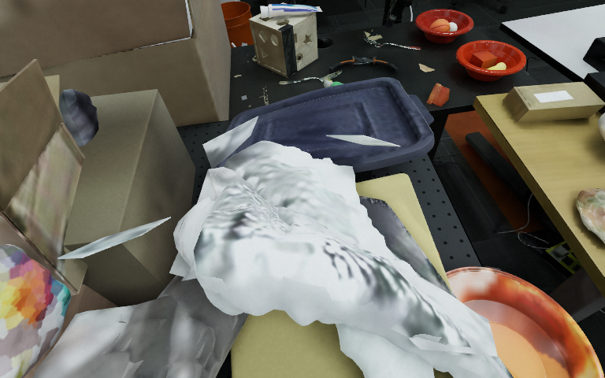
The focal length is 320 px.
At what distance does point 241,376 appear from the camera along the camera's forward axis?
0.335 metres

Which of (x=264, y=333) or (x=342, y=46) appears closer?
(x=264, y=333)

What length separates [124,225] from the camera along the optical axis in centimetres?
34.7

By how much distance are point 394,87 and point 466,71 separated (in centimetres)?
44.6

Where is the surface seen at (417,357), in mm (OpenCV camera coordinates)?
(106, 154, 296)

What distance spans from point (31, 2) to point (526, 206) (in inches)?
69.06

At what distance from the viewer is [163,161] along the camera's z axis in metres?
0.483

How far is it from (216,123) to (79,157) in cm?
35.7

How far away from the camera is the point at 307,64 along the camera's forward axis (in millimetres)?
1023

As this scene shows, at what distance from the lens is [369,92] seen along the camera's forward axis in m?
0.653

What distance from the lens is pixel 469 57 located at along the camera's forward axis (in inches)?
37.04

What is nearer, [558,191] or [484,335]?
[484,335]

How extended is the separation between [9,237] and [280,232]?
0.230m

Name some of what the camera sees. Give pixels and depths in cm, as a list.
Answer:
- red bowl [459,17]: 105.9 cm
- wooden box [302,39]: 94.9 cm
- small brown cardboard box [582,105]: 70.0 cm
- pliers [368,60]: 99.1 cm

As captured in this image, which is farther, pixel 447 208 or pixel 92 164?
pixel 447 208

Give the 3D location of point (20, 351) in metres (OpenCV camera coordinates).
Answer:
(-0.237, 0.137, 0.271)

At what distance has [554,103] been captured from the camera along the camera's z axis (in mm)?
712

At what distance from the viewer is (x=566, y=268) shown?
1.251 m
